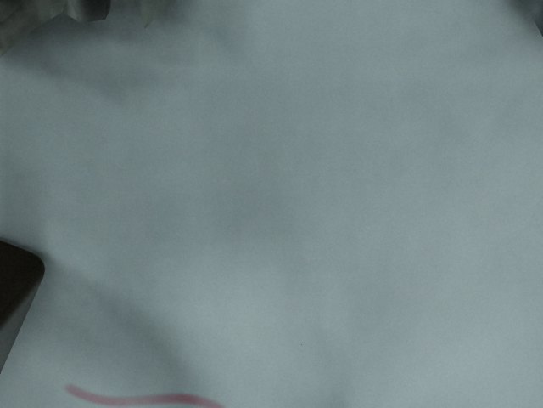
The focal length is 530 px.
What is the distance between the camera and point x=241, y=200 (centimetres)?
Looks like 8.3 centimetres.

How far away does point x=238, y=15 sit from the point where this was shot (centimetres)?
Close to 7.2 centimetres.

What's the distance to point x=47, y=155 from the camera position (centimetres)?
I'd say 8.1 centimetres.

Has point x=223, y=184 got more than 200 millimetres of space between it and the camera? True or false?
False.

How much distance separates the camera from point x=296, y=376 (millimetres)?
Approximately 97 millimetres.

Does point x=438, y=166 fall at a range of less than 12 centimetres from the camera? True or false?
True.

